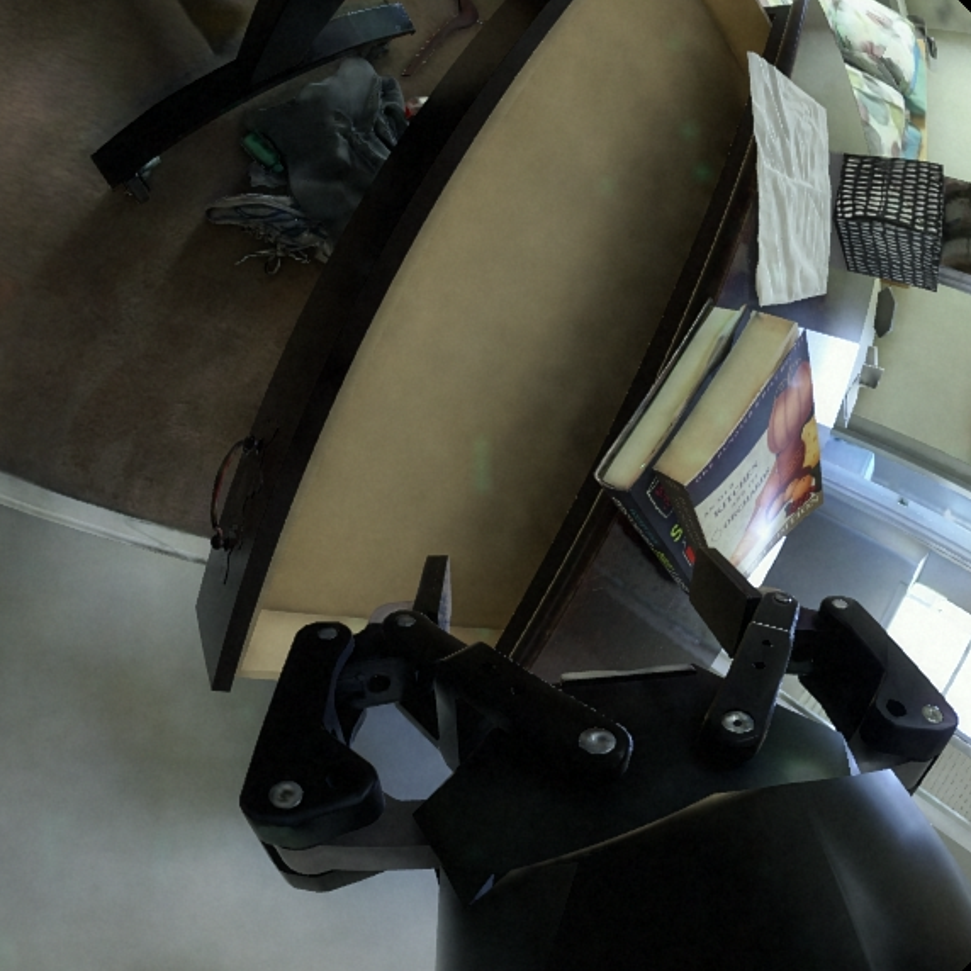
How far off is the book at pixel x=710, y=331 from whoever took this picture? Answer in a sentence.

Judging by eye, the book at pixel x=710, y=331 is 0.258 m from the camera.

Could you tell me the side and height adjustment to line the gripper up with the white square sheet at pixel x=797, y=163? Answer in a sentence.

In the plane perpendicular to the gripper's axis, the tool must move to align with the white square sheet at pixel x=797, y=163 by 0.239 m to the right and 0.261 m up.

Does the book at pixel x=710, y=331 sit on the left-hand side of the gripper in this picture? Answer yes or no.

No.

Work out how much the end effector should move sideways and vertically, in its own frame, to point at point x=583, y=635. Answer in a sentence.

Aligning the claw with point x=583, y=635 in gripper coordinates takes 0.043 m to the right and 0.128 m down.

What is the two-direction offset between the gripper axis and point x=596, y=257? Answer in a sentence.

To line the gripper up with point x=596, y=257, it should move 0.062 m to the right and 0.154 m up.

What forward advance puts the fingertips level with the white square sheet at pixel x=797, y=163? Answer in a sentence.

The forward distance from the fingertips along the gripper's axis to the white square sheet at pixel x=797, y=163 is 0.194 m.

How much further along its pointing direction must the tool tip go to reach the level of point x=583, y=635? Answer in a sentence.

The forward distance from the fingertips along the gripper's axis to point x=583, y=635 is 0.134 m.

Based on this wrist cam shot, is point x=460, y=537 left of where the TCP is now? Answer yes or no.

Yes.

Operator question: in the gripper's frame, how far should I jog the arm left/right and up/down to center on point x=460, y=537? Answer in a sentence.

The sideways and vertical offset from the gripper's axis to point x=460, y=537 is 0.050 m to the left and 0.079 m down.

